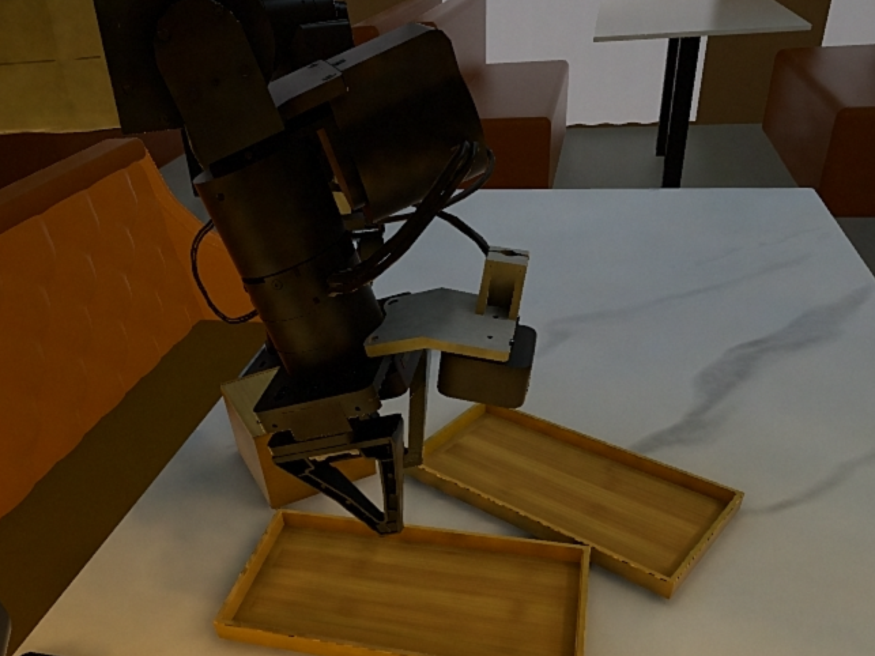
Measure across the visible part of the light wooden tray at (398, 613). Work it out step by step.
Physical size ~ 28.1 cm
Opposite edges: (245, 567), (586, 624)
Size in pixels = sqrt((586 - 245)**2 + (624 - 567)**2) = 346 px
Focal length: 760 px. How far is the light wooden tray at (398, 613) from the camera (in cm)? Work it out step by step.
Distance from the camera = focal length * physical size / size in pixels = 760 * 28.1 / 346 = 61.7 cm
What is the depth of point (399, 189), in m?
0.343
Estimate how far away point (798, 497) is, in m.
0.684
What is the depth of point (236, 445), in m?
0.833
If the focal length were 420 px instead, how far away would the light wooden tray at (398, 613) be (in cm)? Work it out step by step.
Distance from the camera = focal length * physical size / size in pixels = 420 * 28.1 / 346 = 34.1 cm
